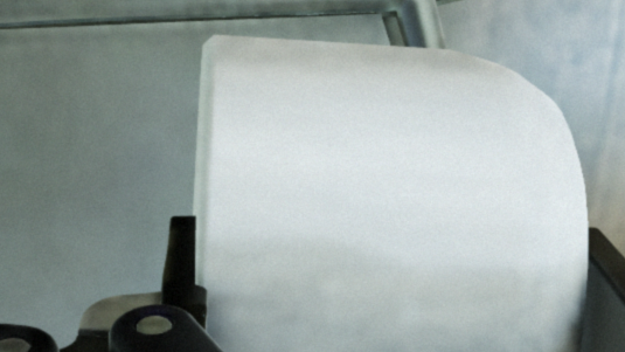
### which one is more distant the point at (48,236) or the point at (326,126)
Answer in a sentence.
It's the point at (48,236).

### closer one? the point at (171,39) / the point at (318,316)
Answer in a sentence.
That would be the point at (318,316).

### If you measured from the camera, would the point at (217,92) or the point at (589,5) be closer? Answer in a sentence.
Pretty sure it's the point at (217,92).

### the depth at the point at (0,56)? Tell me briefly.
Around 380 millimeters.

### How far apart, point to point, are the point at (48,236) and the point at (326,126)? Answer in a sentence.
I get 289 millimeters.

### How far apart, point to point, are the point at (0,56) and the point at (589,5)? Tell me briefly.
Best guess: 808 millimeters.

